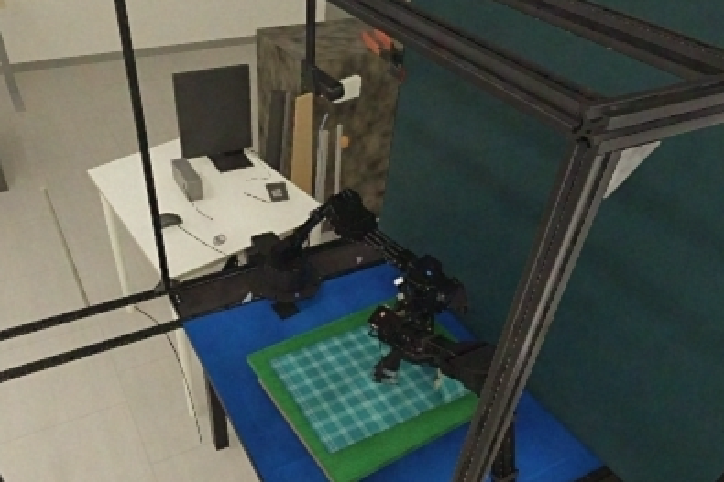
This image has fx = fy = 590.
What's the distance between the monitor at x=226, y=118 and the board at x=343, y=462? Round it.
5 ft
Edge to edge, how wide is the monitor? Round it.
1 ft
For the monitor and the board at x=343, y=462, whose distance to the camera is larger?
the monitor
